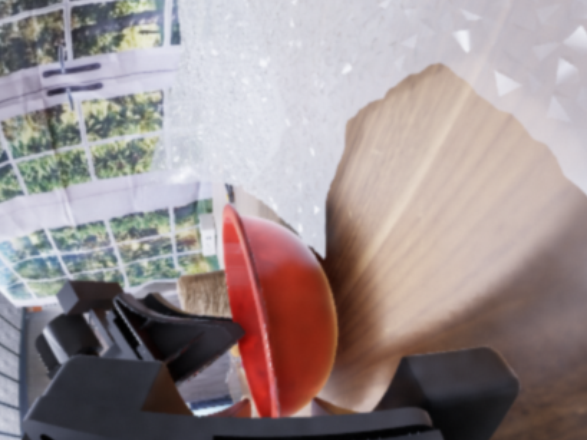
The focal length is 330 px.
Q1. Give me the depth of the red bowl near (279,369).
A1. I'd say 5.8in.

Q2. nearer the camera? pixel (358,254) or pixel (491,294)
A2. pixel (491,294)

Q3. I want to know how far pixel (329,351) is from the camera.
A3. It's about 6.8in away.

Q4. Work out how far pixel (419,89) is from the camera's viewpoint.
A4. That's 4.1in.

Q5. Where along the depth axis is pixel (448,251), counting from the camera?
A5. Maybe 4.0in.

